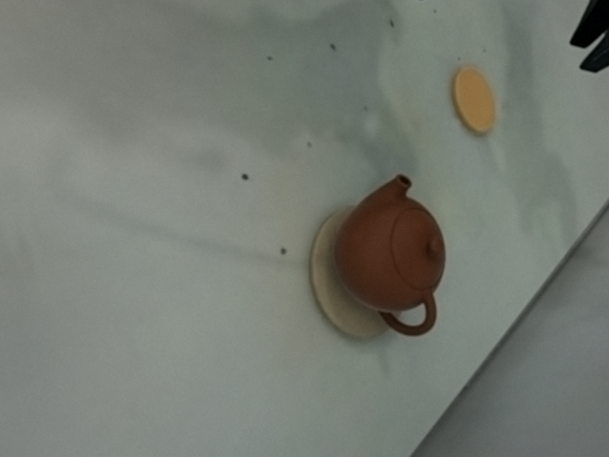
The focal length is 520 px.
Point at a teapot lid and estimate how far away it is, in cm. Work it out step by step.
Pixel: (412, 236)
Endpoints: (417, 209), (417, 288)
Apparent size = 288 - 209 = 79 px
Real size ~ 5.6 cm
Distance from the camera = focal length * real size / apparent size = 520 * 5.6 / 79 = 36.9 cm
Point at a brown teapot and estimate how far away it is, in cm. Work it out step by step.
Pixel: (363, 252)
Endpoints: (358, 203), (435, 324)
Apparent size = sqrt((435 - 358)**2 + (324 - 203)**2) = 143 px
Real size ~ 10.2 cm
Distance from the camera = focal length * real size / apparent size = 520 * 10.2 / 143 = 37.1 cm
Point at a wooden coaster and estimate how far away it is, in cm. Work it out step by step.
Pixel: (472, 102)
Endpoints: (462, 68), (484, 132)
Apparent size = sqrt((484 - 462)**2 + (132 - 68)**2) = 68 px
Real size ~ 7.2 cm
Distance from the camera = focal length * real size / apparent size = 520 * 7.2 / 68 = 55.1 cm
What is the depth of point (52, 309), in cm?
26.7
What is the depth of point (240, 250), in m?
0.347
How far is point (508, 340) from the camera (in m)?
0.542
